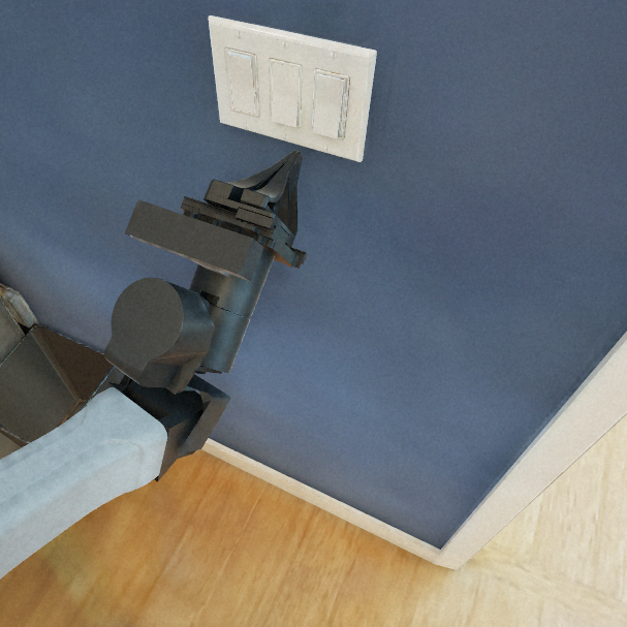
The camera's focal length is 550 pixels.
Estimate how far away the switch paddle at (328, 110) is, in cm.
53.2
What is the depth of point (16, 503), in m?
0.321
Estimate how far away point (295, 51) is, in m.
0.482
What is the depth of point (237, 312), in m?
0.430
